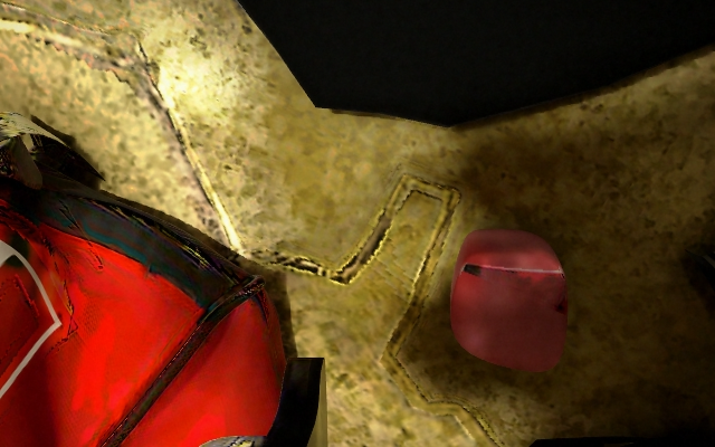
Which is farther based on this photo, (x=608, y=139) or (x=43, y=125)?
(x=43, y=125)

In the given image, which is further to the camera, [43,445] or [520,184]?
[520,184]

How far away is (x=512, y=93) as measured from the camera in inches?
11.49

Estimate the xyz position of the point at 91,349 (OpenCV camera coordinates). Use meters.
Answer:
(-0.103, 0.048, 0.311)

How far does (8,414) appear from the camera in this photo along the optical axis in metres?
0.279

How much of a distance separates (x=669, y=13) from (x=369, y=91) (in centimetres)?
10.7

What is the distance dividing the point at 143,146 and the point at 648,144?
212mm

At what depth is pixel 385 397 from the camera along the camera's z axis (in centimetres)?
37.4

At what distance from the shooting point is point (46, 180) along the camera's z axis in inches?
13.15

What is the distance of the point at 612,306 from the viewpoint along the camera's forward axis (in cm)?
35.0

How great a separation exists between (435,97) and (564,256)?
0.325 ft

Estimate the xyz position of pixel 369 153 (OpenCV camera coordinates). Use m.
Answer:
(0.005, -0.029, 0.341)

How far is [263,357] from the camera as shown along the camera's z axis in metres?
0.333

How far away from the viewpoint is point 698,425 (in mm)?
362

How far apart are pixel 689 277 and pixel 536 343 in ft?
0.283

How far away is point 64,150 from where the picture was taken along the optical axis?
34.8 centimetres

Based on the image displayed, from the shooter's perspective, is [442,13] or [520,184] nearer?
[442,13]

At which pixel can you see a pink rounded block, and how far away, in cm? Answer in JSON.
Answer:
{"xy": [525, 323], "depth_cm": 30.1}
